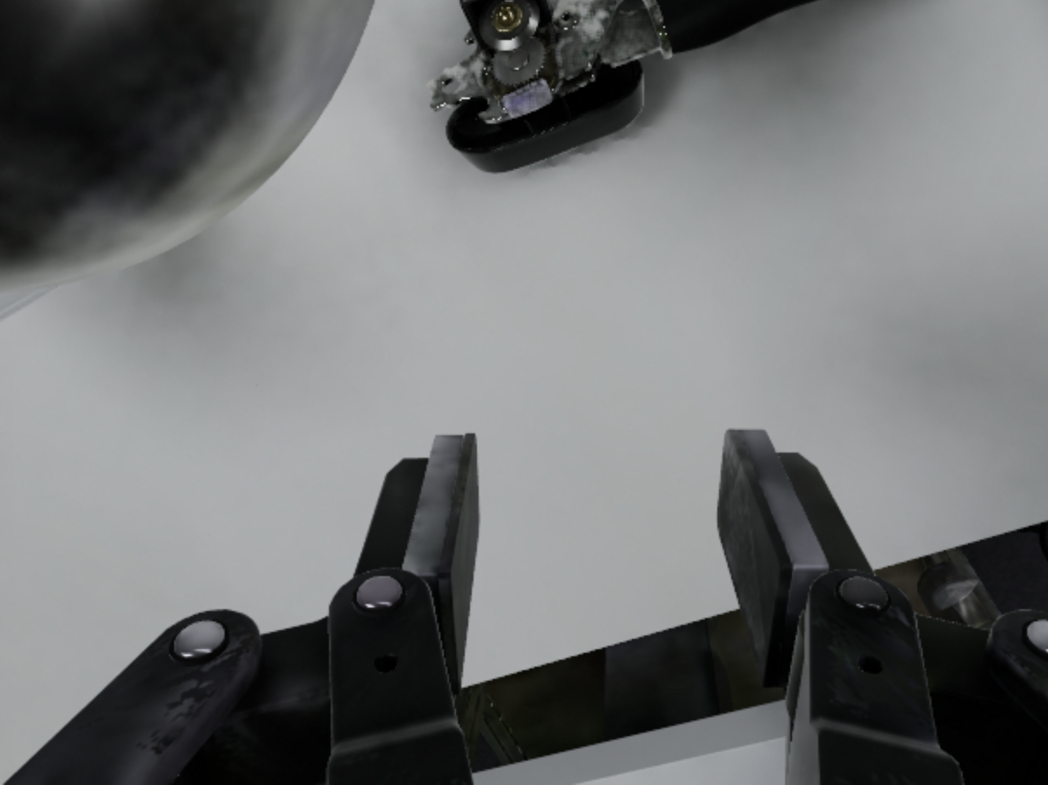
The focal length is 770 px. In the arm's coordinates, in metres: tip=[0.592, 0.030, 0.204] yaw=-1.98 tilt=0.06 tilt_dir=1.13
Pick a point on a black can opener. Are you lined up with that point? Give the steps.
Black can opener: at (566, 40)
Where the gripper would land: (606, 210)
Gap right in the image ≈ -0.014 m
Gap up in the image ≈ 0.063 m
Image right, in the arm's axes = (cos(yaw), sin(yaw)) = (cos(-1.98), sin(-1.98)) = (-0.398, -0.917)
Image up, in the arm's axes = (-sin(yaw), cos(yaw)) = (0.917, -0.398)
Move = gap right × image right + gap up × image up = -0.014 × (-0.398, -0.917) + 0.063 × (0.917, -0.398) = (0.063, -0.012) m
Target = tip + move = (0.592, 0.030) + (0.063, -0.012) = (0.655, 0.018) m
Length of the move = √(0.063² + (-0.012)²) = 0.064 m
Lined up (within 0.02 m)? 0.064 ≥ 0.02, so no
